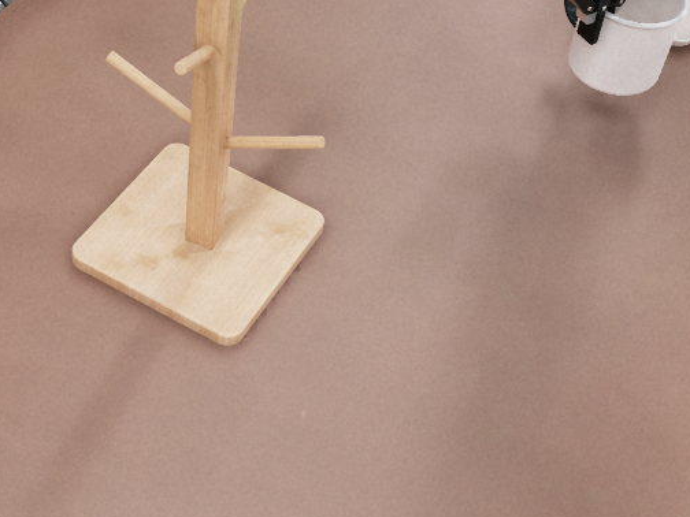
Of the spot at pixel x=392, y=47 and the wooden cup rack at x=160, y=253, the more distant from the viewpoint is the spot at pixel x=392, y=47.
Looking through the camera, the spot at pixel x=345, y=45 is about one hundred twenty-three centimetres away.
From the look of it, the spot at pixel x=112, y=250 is one hundred centimetres from the camera.
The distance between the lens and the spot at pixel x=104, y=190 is one hundred six centimetres.
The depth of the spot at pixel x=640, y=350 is one hundred three centimetres.
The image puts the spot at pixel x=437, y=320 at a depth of one hundred two centimetres.
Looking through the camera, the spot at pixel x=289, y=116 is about one hundred fifteen centimetres away.
